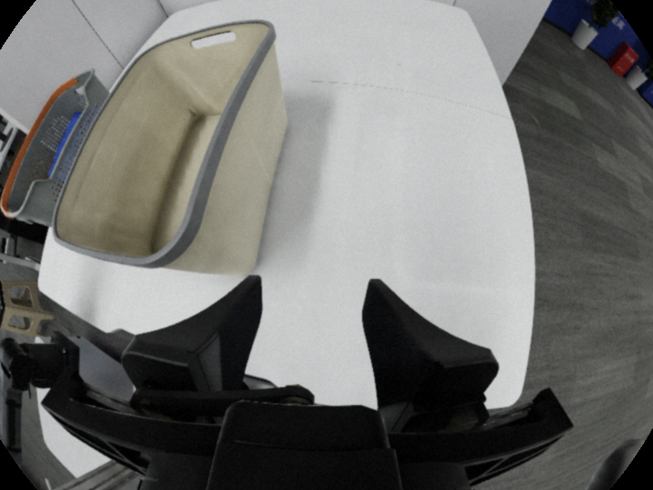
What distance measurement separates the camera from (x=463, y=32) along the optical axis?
0.530 m

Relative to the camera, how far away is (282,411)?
0.027 meters

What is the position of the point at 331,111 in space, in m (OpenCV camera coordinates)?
(0.009, -0.258, 0.457)

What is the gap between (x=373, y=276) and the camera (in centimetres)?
38.2

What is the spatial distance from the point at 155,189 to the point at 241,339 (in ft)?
1.430

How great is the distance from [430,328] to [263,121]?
32.6cm

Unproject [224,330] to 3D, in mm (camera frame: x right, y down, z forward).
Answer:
(-32, 27, 74)

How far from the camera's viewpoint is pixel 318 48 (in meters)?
0.512

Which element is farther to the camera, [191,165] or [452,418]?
[191,165]

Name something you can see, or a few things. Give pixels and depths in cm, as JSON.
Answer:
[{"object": "grey perforated basket", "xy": [39, 190], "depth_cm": 27.0}, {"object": "beige storage bin", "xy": [134, 184], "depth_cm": 34.4}]

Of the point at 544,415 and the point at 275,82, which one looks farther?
the point at 275,82

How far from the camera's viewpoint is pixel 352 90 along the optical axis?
0.469m

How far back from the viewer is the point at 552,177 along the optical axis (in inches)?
47.10

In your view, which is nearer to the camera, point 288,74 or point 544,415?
point 544,415

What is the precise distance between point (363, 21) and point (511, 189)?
1.972 ft

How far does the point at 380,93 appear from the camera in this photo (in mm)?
465

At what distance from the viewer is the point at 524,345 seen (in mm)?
339

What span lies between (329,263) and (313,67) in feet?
1.457
